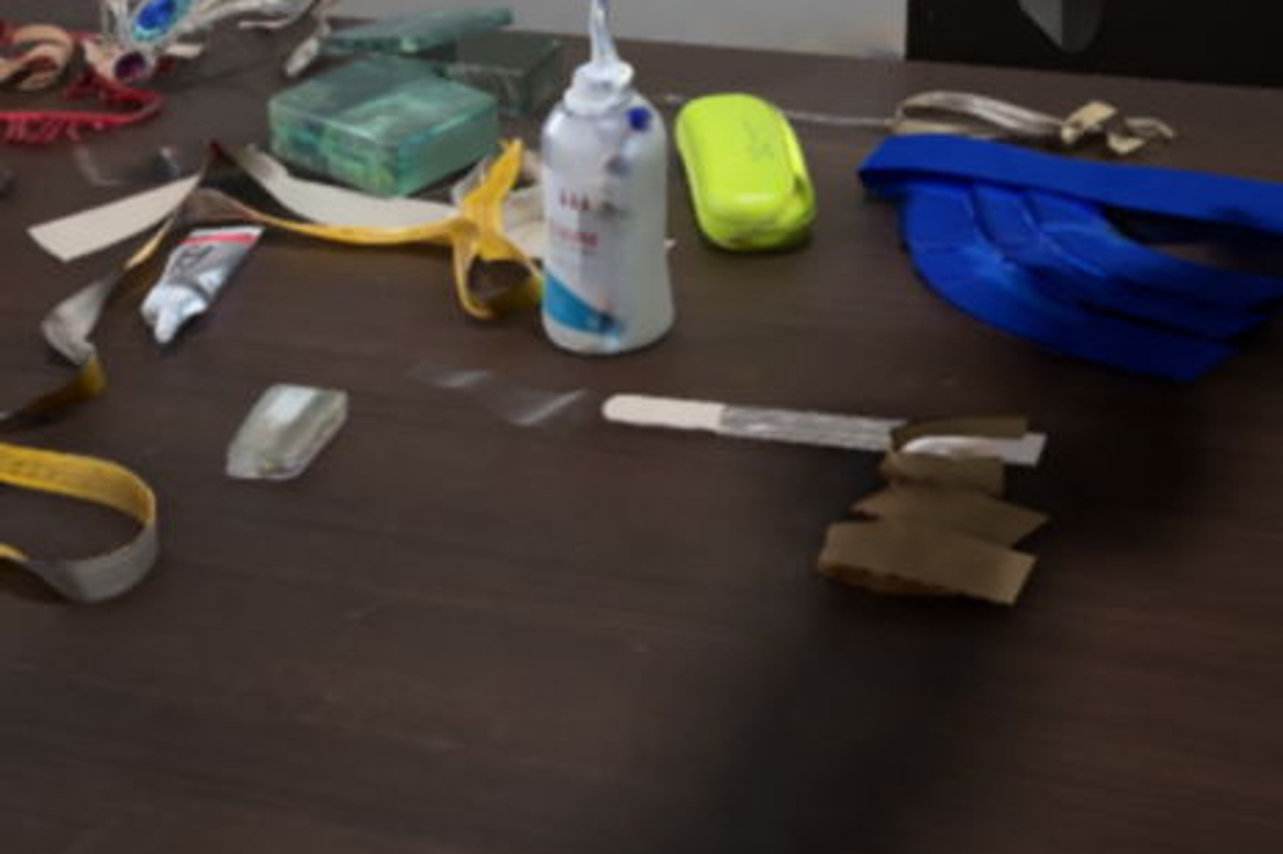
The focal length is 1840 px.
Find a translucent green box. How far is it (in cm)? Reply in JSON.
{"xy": [374, 147], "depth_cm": 103.7}
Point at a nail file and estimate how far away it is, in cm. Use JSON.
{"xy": [659, 410], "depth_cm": 83.7}
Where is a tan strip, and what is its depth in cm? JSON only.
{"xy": [960, 523], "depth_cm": 75.1}
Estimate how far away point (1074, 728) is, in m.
0.653
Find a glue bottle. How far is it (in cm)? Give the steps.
Pixel: (623, 236)
Endpoints: (599, 110), (610, 353)
Span in the image = √((610 - 599)² + (353 - 110)²) = 243 px
Physical span ≈ 11.9 cm
Distance from the camera = focal length × physical span / span in the image = 1840 × 11.9 / 243 = 90.1 cm
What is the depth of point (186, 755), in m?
0.643
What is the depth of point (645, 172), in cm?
84.8
